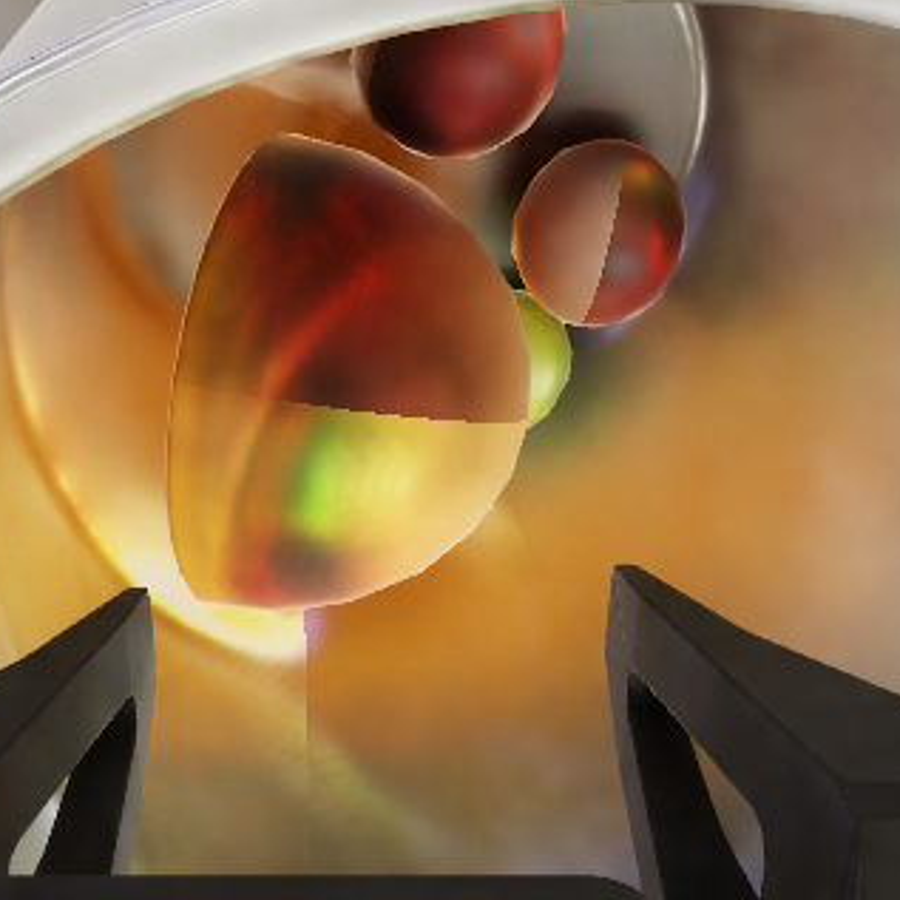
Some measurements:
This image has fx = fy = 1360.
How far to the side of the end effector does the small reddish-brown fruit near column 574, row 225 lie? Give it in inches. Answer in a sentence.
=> The arm's lateral step to align the jaws with the small reddish-brown fruit near column 574, row 225 is 1.2 inches to the right.
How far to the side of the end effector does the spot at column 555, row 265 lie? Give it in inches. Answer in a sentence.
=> The arm's lateral step to align the jaws with the spot at column 555, row 265 is 1.1 inches to the right.
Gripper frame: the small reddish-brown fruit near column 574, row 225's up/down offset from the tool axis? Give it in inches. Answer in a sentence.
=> Relative to where the jaws point in the wrist view, the small reddish-brown fruit near column 574, row 225 is 1.3 inches up.
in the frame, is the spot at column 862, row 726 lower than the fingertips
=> Yes.
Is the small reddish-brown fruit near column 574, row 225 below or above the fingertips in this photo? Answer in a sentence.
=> In the photo, the small reddish-brown fruit near column 574, row 225 is above the fingertips.
